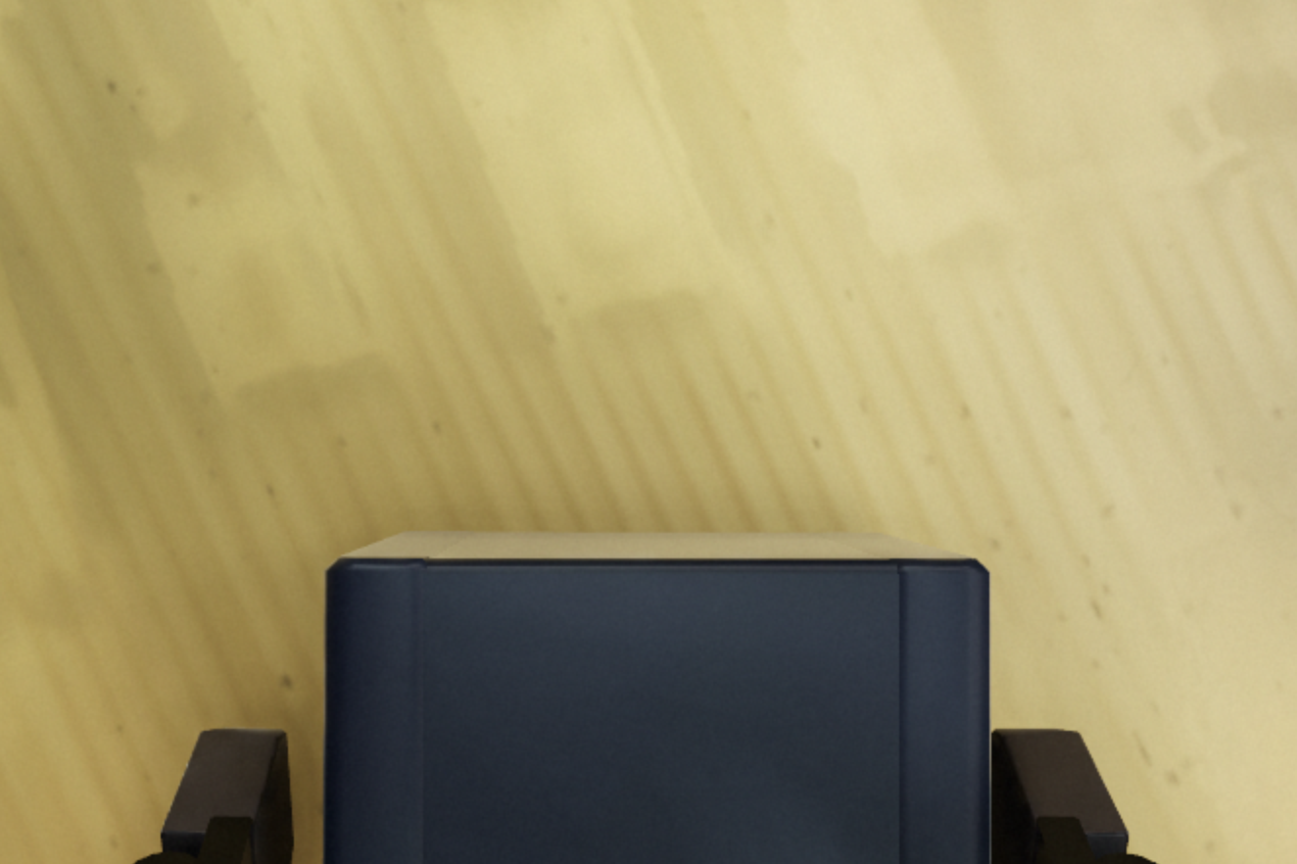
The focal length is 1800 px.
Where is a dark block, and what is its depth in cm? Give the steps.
Position in the image: (475, 653)
Edge pixels: (323, 791), (990, 791)
Size in the image = 990 - 323 = 667 px
Physical size ≈ 5.8 cm
Depth = focal length · physical size / size in the image = 1800 · 5.8 / 667 = 15.7 cm
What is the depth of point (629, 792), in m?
0.158
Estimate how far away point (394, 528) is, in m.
0.220
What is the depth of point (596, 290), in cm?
22.0
